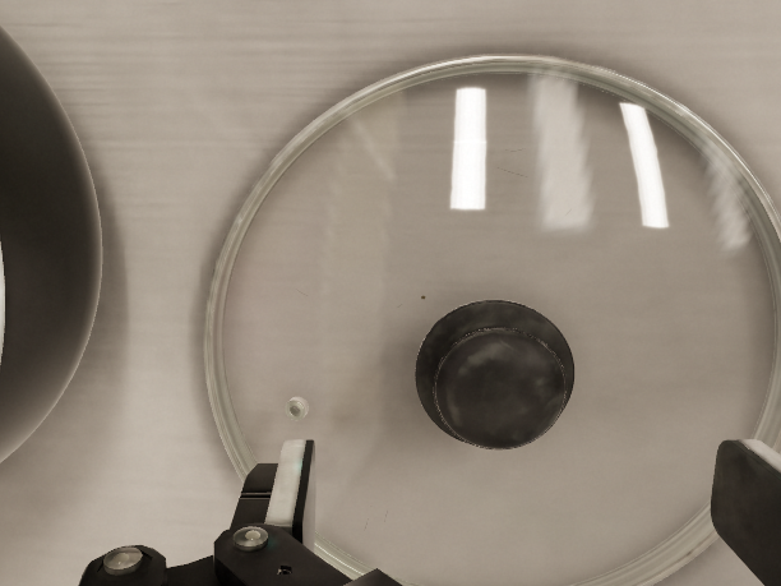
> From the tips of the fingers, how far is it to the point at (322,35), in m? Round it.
About 0.19 meters.
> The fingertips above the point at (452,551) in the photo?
Yes.
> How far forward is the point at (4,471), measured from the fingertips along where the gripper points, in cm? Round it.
About 16 centimeters.
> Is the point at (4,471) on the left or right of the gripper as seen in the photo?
Left.
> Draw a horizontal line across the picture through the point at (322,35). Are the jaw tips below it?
Yes.
